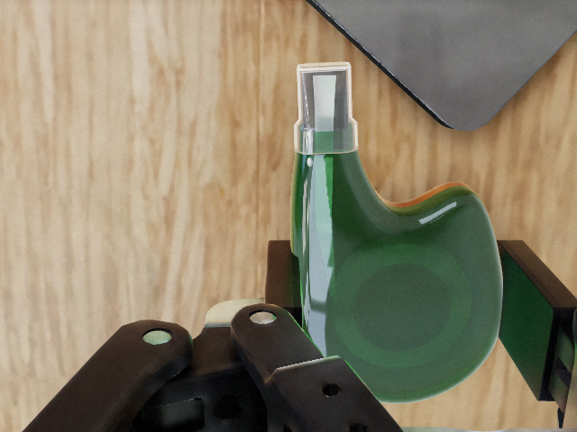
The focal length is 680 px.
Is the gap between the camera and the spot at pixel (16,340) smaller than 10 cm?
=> no
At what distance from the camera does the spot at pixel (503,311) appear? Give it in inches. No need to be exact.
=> approx. 6 in
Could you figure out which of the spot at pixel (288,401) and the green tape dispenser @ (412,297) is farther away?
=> the green tape dispenser @ (412,297)
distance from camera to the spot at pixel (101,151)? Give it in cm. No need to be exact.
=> approx. 19 cm
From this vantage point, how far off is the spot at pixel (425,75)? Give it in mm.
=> approx. 181 mm
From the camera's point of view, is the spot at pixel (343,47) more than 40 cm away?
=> no
